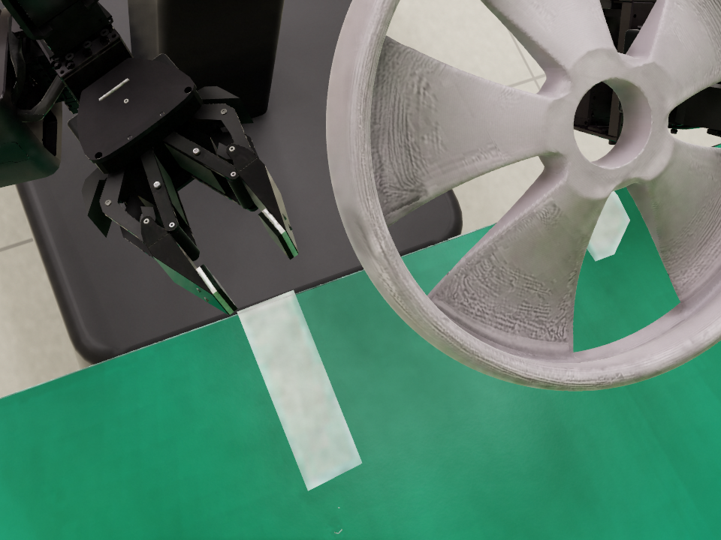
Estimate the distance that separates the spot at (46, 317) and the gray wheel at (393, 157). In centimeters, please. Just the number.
122.7
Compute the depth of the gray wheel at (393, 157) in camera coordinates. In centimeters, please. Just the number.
56.8
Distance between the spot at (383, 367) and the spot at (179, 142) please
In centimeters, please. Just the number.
31.8
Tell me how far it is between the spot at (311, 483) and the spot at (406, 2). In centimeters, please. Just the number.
132.0
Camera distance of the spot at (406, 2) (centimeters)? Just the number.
197.9
